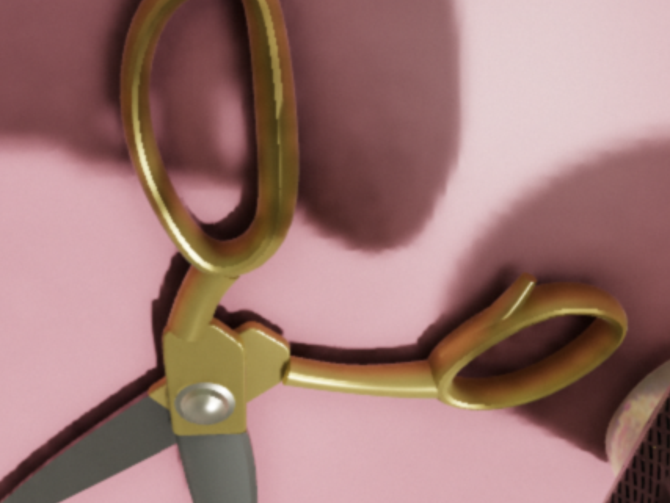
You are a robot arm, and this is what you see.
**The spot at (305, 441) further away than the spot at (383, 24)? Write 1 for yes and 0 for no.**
1

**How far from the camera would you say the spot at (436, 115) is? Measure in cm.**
15.2cm

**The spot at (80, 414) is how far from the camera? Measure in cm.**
18.8cm

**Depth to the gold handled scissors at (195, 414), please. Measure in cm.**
17.4cm

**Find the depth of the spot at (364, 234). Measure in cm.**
16.6cm

